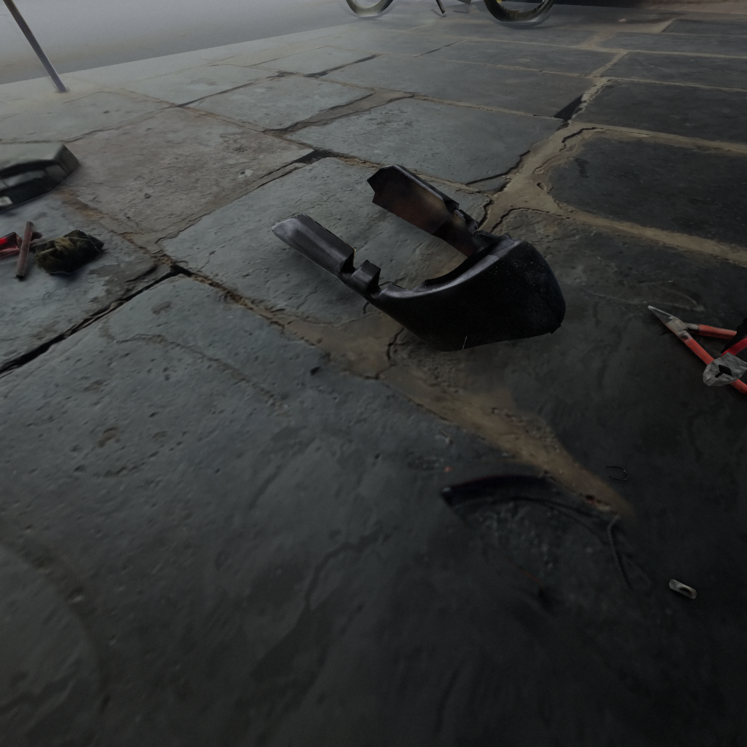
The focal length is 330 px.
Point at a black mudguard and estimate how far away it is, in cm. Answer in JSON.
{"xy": [529, 298], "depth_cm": 43.2}
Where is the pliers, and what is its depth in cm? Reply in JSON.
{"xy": [724, 367], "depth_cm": 38.3}
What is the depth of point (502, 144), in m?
1.04
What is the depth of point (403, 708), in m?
0.28
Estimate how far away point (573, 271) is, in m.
0.64
